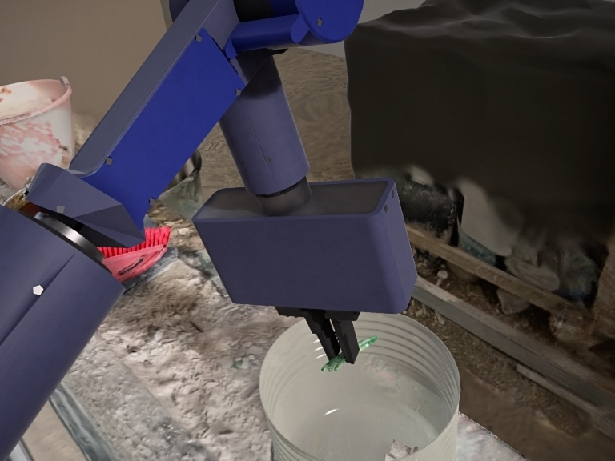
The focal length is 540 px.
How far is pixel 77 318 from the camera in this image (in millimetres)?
207

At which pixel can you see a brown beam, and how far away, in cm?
(547, 318), 156.6 cm

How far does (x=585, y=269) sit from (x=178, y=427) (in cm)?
129.0

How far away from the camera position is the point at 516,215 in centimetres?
159.6

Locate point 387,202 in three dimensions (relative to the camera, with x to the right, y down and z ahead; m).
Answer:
(0.050, -0.017, 0.346)

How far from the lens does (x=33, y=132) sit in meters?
1.034

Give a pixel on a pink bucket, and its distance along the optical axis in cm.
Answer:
[22, 118], 100.1 cm

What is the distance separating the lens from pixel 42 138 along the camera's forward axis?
3.459 feet

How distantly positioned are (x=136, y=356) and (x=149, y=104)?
1.803 ft

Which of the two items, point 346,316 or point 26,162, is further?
point 26,162

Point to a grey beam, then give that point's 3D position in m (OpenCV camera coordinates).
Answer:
(587,402), at (0.676, 0.418, 1.342)

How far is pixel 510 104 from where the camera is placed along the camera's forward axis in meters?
1.464

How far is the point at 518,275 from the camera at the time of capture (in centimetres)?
170.4

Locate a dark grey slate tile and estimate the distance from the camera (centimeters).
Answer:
[170, 252], 88.5 centimeters

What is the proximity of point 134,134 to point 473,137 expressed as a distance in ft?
4.849

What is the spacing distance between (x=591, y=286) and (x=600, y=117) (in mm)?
480

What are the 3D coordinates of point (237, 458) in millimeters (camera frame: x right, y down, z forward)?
(-76, 245, 581)

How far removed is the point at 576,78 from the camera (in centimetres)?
132.4

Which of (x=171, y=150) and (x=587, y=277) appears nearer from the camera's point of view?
(x=171, y=150)

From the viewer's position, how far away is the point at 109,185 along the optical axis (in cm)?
22.8

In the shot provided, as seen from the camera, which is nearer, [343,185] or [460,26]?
[343,185]
